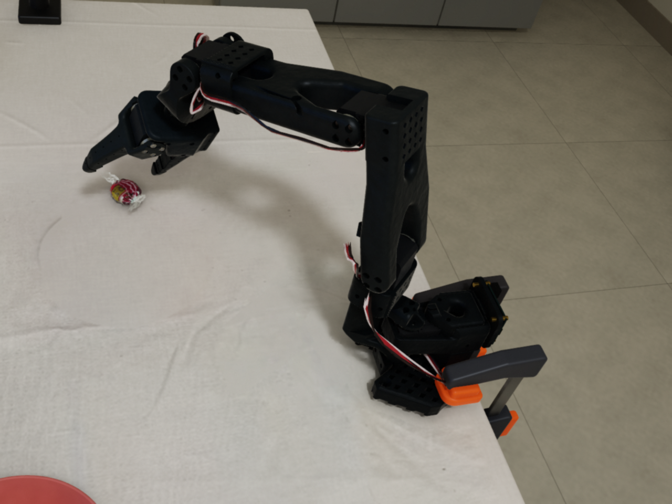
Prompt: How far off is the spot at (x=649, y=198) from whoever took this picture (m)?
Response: 2.148 m

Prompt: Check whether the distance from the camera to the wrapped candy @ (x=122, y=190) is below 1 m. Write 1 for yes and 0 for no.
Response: 1

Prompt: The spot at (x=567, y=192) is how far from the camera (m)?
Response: 2.094 m

